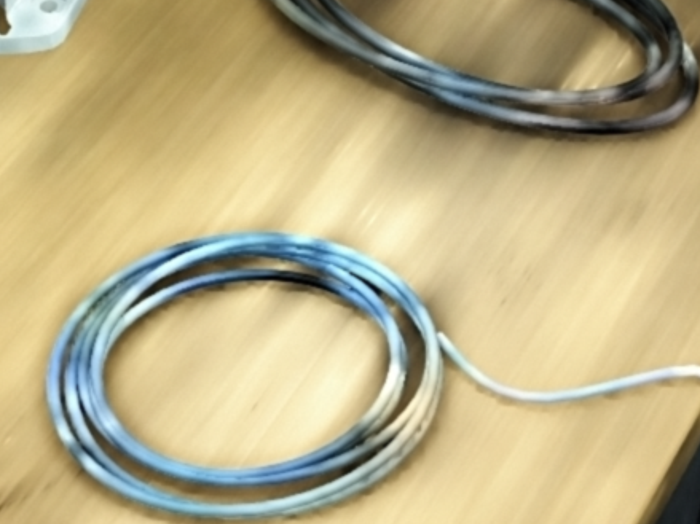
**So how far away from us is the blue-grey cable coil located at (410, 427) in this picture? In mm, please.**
974 mm

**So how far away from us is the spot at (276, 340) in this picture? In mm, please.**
1018 mm

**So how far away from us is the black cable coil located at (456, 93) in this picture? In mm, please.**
1107 mm

